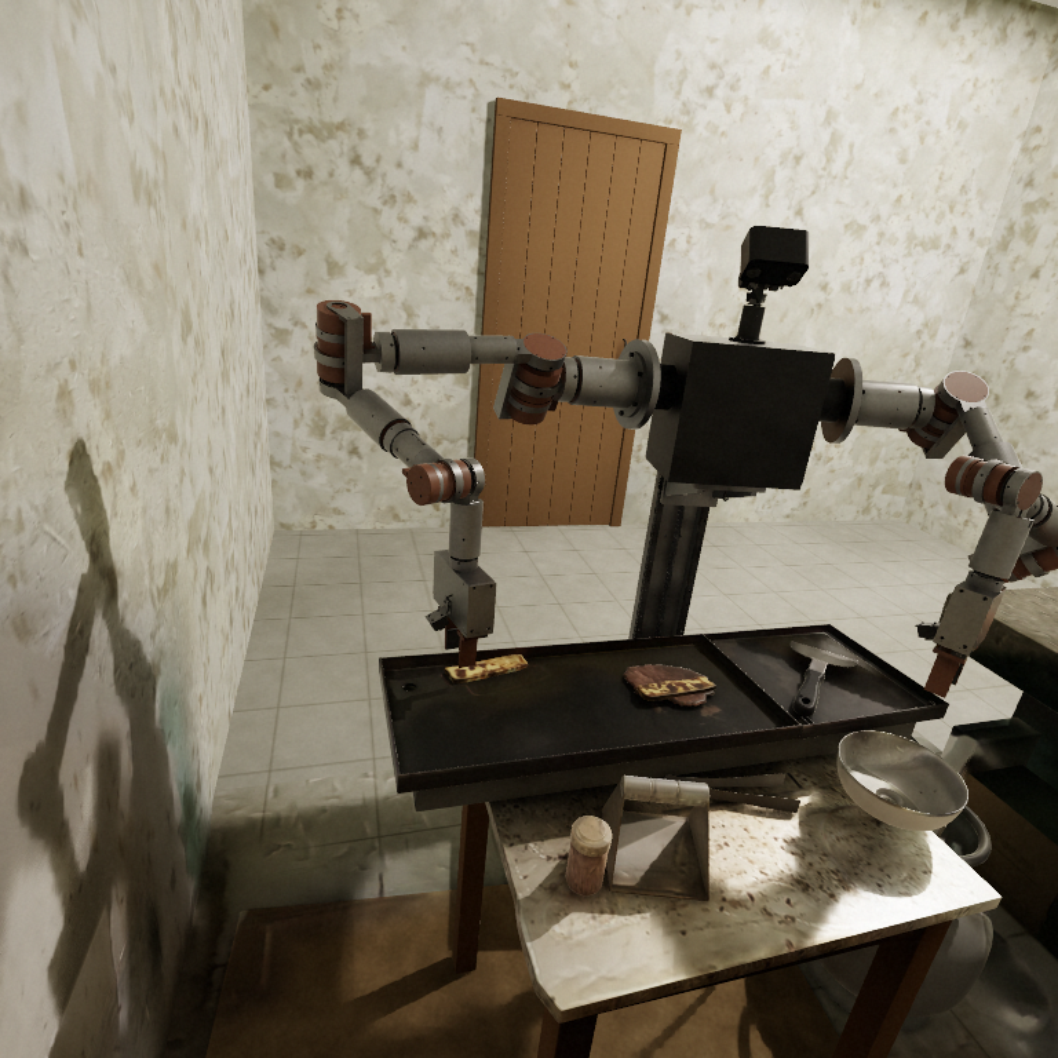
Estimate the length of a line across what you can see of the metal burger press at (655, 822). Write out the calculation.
Real span: about 13.6 cm
Opposite edges: (655, 778), (655, 896)
Apparent span = 896 - 778 = 118 px
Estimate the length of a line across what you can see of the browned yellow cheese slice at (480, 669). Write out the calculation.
Real span: about 13.4 cm
Opposite edges: (449, 676), (525, 661)
Apparent span = sqrt((525 - 449)^2 + (676 - 661)^2) = 77 px
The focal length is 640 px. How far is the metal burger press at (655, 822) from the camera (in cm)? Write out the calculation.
Depth = focal length * real span / apparent span = 640 * 13.6 / 118 = 73.8 cm
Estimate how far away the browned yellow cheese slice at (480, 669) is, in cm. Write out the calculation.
Depth = focal length * real span / apparent span = 640 * 13.4 / 77 = 111.4 cm
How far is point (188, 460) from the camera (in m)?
1.54
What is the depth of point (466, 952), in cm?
135.4
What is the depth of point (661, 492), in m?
1.55
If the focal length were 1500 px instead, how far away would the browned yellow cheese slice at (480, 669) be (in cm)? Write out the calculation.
Depth = focal length * real span / apparent span = 1500 * 13.4 / 77 = 261.0 cm
